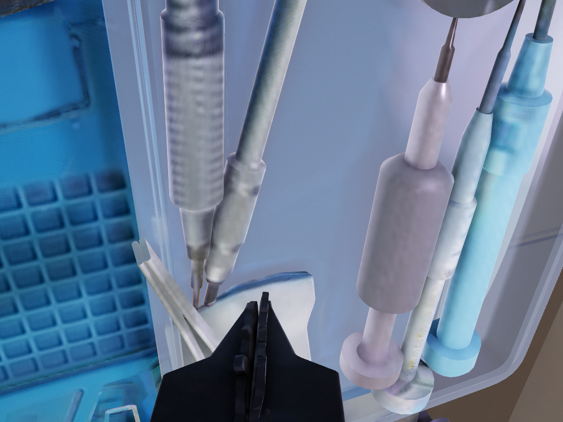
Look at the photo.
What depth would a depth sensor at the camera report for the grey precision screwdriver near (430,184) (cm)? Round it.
That's 14 centimetres.

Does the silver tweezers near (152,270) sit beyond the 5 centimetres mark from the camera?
yep

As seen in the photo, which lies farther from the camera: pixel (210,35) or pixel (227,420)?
It would be pixel (210,35).

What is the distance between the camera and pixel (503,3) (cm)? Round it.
About 13 centimetres from the camera.

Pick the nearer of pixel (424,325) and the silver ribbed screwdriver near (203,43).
Going with the silver ribbed screwdriver near (203,43).

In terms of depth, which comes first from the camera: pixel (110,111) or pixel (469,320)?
I'd say pixel (110,111).

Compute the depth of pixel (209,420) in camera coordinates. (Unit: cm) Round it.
The depth is 8 centimetres.

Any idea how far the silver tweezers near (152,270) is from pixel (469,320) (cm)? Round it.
Straight line: 11 centimetres.

